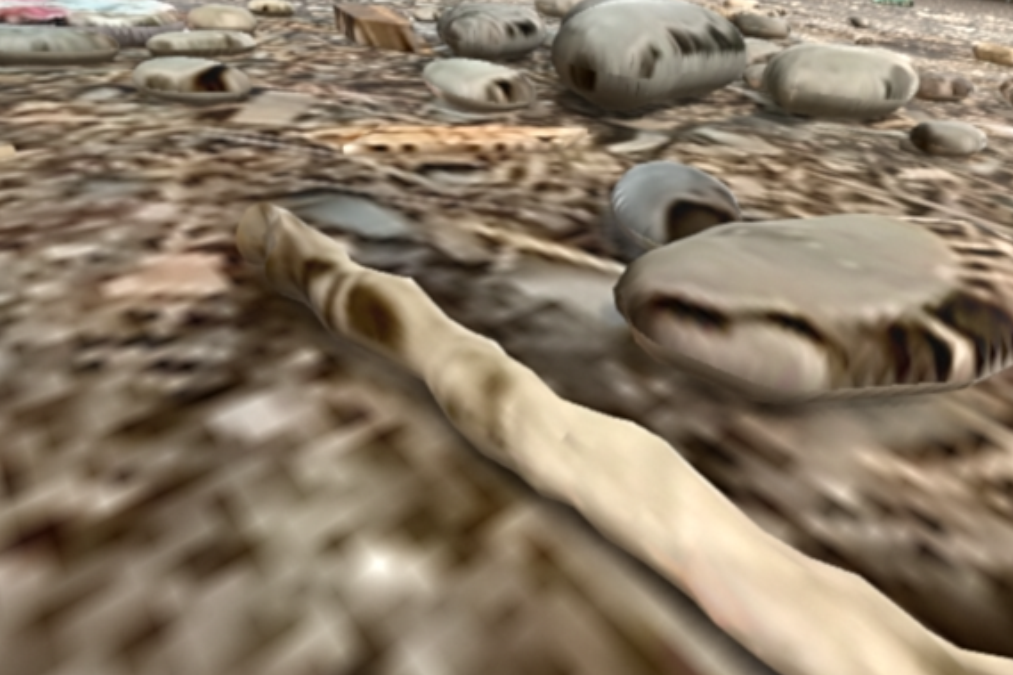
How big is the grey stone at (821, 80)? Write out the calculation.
True size ~ 8.2 cm
Edges: (761, 80), (918, 80)
Size in the image = 918 - 761 = 157 px
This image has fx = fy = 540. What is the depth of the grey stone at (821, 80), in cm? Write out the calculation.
Depth = focal length * true size / size in the image = 540 * 8.2 / 157 = 28.2 cm
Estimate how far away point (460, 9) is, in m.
0.29
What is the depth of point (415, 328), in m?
0.08
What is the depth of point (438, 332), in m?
0.08
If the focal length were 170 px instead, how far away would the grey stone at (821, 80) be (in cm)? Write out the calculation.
Depth = focal length * true size / size in the image = 170 * 8.2 / 157 = 8.9 cm
